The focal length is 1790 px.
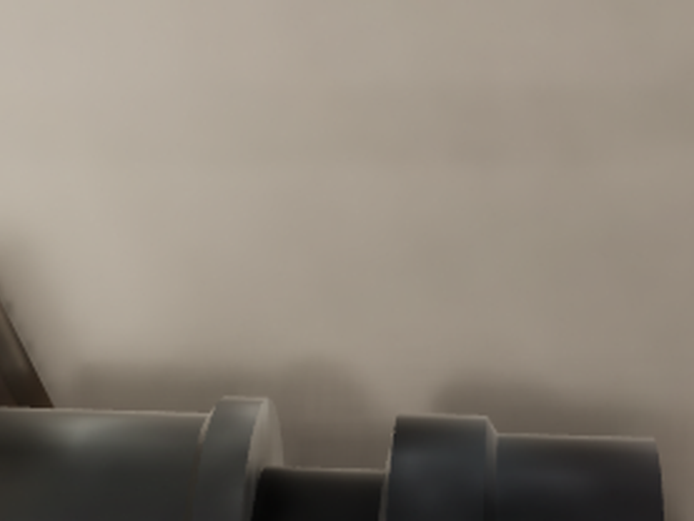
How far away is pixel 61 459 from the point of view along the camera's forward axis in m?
0.148

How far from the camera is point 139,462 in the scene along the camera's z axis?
0.147 meters

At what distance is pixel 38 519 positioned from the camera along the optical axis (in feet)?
0.473

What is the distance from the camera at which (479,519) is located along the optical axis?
141 millimetres

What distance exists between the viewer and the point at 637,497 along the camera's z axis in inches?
5.66

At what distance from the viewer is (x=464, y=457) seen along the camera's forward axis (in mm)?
146

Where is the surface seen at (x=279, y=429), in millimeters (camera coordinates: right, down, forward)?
(-6, 16, 166)

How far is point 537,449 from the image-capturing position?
0.491ft

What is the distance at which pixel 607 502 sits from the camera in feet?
0.471

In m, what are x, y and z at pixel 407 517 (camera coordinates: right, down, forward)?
(0.005, 0.020, 0.142)

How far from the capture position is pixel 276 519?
0.486 ft
